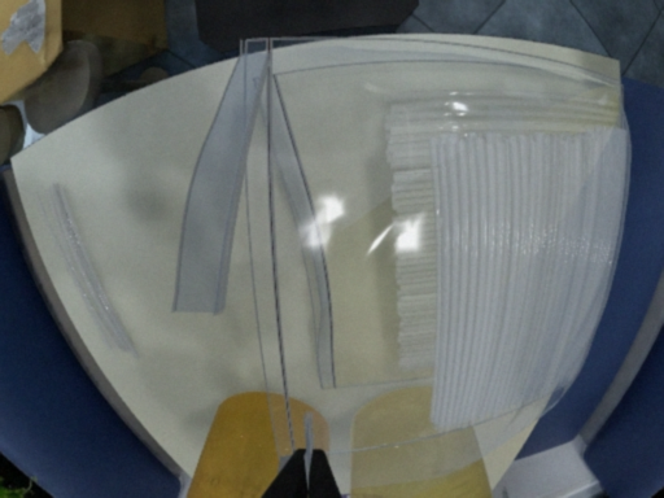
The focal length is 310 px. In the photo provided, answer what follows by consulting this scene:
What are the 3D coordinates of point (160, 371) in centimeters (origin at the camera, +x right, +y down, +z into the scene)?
(-20.2, 14.4, 31.0)

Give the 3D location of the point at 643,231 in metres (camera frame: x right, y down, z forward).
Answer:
(0.793, -0.044, 0.512)

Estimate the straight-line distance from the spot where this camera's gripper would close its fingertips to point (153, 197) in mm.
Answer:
222

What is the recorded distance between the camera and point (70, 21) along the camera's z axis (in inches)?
16.56

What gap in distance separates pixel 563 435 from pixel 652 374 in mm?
508

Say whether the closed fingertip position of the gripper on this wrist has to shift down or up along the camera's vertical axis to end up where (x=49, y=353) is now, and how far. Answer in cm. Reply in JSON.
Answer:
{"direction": "down", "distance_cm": 22.8}

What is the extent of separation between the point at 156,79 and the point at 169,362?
110.0cm

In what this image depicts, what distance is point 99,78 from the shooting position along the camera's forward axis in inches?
20.18

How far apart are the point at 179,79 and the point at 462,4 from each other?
1104 mm

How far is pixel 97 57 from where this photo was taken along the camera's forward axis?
19.31 inches

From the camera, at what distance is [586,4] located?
0.688m

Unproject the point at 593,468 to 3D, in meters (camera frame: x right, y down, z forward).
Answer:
(1.102, 0.927, 0.750)

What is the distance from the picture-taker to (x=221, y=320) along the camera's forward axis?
0.268m

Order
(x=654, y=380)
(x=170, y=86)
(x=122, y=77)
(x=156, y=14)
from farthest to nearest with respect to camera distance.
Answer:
(x=122, y=77)
(x=156, y=14)
(x=654, y=380)
(x=170, y=86)

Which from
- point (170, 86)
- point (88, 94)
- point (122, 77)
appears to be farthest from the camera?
point (122, 77)

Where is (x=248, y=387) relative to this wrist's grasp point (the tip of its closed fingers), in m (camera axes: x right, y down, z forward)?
(-0.084, 0.082, 0.225)

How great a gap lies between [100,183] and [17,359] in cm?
76.0

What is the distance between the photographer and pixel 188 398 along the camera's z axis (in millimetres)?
328

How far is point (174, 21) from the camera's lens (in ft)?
2.763

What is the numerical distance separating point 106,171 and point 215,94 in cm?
12.0

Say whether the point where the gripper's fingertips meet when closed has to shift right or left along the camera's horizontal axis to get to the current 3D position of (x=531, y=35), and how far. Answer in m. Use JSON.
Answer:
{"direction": "right", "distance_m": 0.745}

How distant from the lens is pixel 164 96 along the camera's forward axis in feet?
0.612

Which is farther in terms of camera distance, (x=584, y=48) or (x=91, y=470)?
(x=584, y=48)

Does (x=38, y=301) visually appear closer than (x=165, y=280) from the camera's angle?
No

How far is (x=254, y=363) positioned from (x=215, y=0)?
90.1cm

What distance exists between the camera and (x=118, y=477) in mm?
709

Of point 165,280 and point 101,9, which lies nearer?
point 165,280
